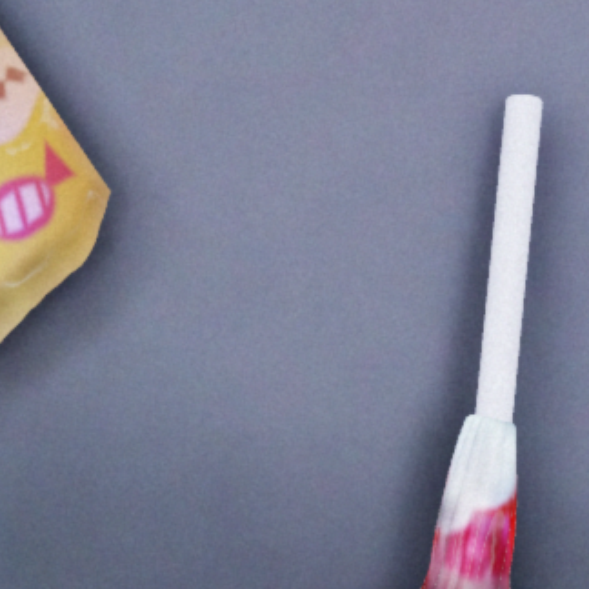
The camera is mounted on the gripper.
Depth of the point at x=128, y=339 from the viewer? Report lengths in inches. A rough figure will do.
5 in.
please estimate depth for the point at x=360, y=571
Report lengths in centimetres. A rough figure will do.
13 cm.
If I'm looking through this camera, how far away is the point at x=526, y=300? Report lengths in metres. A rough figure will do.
0.13 m.
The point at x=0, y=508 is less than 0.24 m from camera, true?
Yes.
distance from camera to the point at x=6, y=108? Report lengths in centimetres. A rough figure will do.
12 cm.
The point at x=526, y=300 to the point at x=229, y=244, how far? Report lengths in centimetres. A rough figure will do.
3 cm.
